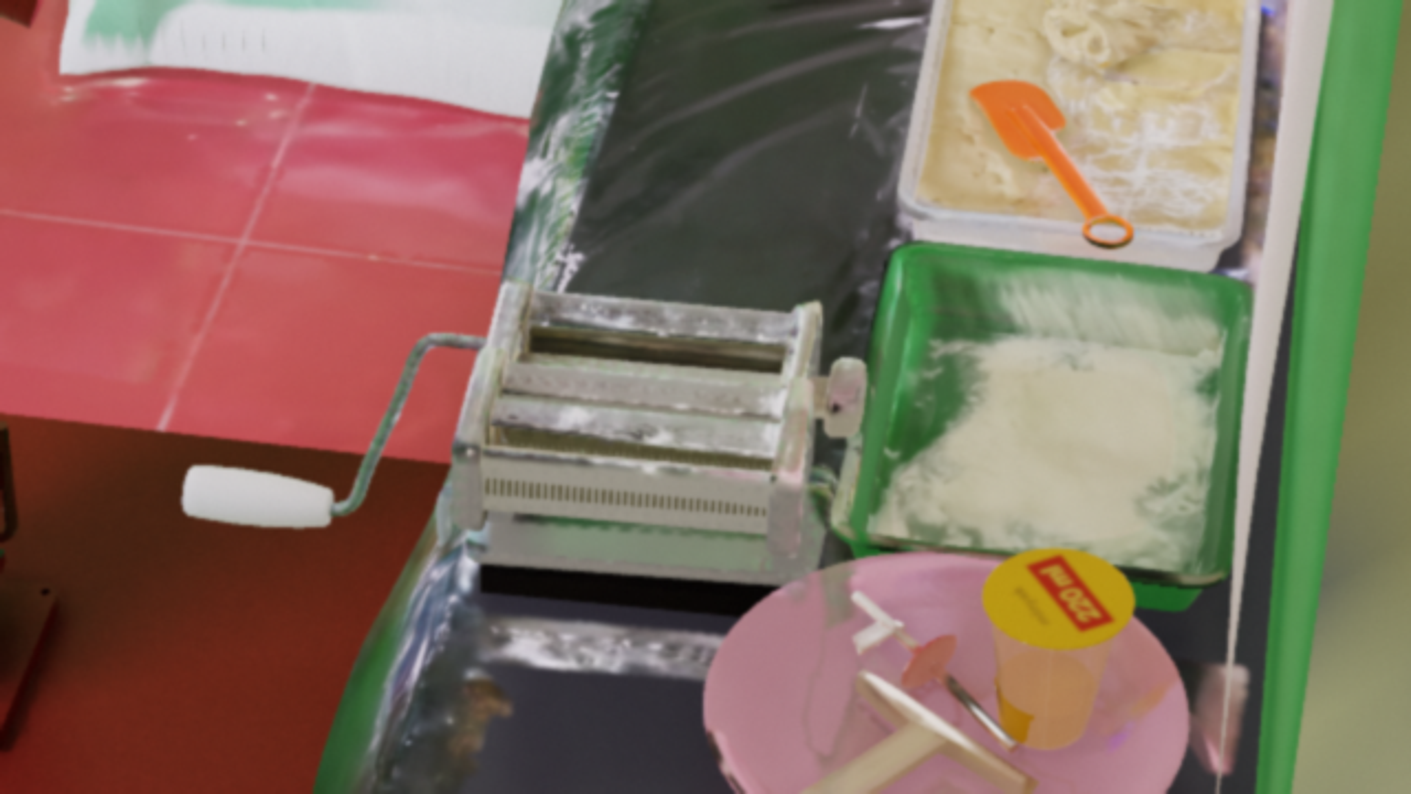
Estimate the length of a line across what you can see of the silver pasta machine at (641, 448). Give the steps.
Actual span ≈ 17.6 cm
Edges: (456, 432), (813, 463)
Apparent span = √((813 − 456)² + (463 − 432)²) = 358 px
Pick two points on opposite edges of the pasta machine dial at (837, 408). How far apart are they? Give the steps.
Actual span ≈ 3.9 cm
Edges: (837, 360), (837, 436)
Apparent span = 436 − 360 = 76 px
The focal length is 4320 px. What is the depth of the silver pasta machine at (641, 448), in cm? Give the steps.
Distance = focal length × actual span ÷ apparent span = 4320 × 17.6 ÷ 358 = 212.4 cm
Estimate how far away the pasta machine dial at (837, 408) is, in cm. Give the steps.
Distance = focal length × actual span ÷ apparent span = 4320 × 3.9 ÷ 76 = 221.7 cm
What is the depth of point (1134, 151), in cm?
251.1
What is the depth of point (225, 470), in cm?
229.7
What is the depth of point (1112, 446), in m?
2.324
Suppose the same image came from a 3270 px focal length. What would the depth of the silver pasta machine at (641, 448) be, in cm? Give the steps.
Distance = focal length × actual span ÷ apparent span = 3270 × 17.6 ÷ 358 = 160.8 cm
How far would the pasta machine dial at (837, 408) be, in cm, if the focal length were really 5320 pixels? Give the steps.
Distance = focal length × actual span ÷ apparent span = 5320 × 3.9 ÷ 76 = 273.0 cm
